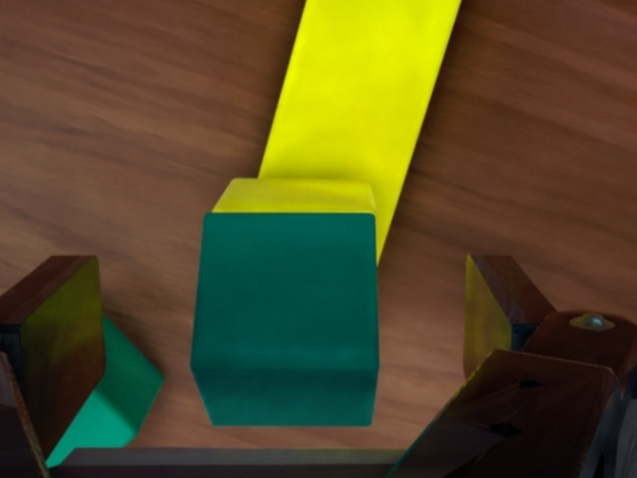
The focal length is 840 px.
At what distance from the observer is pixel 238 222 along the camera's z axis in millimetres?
141

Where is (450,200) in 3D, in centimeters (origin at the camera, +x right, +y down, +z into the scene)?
(3.0, -0.9, 18.9)

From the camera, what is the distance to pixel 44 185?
19.0 cm

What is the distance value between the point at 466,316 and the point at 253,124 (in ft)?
0.231

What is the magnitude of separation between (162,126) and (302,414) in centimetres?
7.5

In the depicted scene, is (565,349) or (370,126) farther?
(370,126)

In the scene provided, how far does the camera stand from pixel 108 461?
7.3 cm

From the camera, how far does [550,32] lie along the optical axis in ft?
0.588

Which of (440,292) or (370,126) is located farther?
(440,292)

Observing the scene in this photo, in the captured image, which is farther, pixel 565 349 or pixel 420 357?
pixel 420 357

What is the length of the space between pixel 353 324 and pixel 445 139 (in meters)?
0.068

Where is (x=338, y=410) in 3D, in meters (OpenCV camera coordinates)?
(0.003, 0.029, 0.144)

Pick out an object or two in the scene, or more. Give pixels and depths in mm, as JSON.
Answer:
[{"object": "green block", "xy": [309, 337], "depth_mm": 131}]

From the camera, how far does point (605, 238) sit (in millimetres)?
190

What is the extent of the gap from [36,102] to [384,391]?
0.103 metres

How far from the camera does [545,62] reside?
7.12 inches

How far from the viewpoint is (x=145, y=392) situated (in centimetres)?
18.7

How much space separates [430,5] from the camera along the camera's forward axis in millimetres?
164
